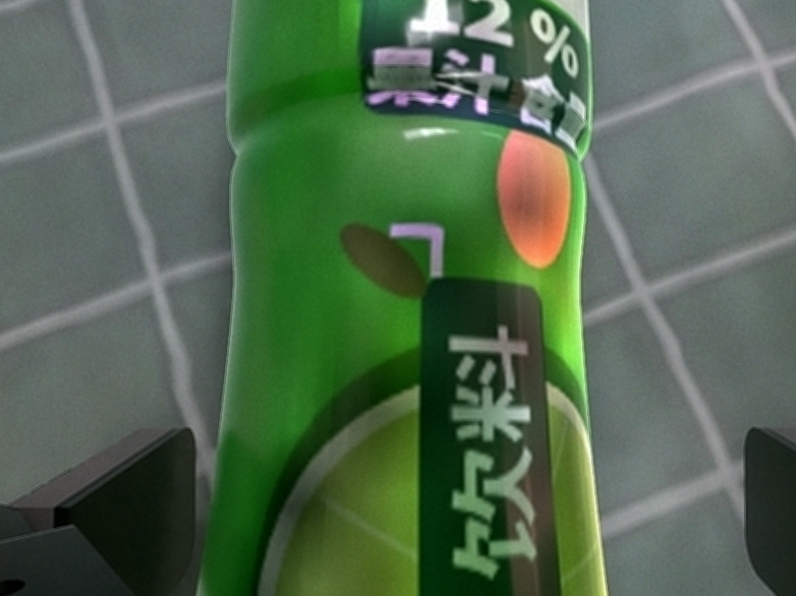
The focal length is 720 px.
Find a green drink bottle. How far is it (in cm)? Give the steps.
Position in the image: (368, 71)
Endpoints: (232, 246), (582, 246)
Size in the image = 582 - 232 = 350 px
True size ≈ 5.3 cm
Depth = focal length * true size / size in the image = 720 * 5.3 / 350 = 10.9 cm
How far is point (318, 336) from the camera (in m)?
0.094
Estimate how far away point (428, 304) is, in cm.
9.4
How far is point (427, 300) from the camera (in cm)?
9.4
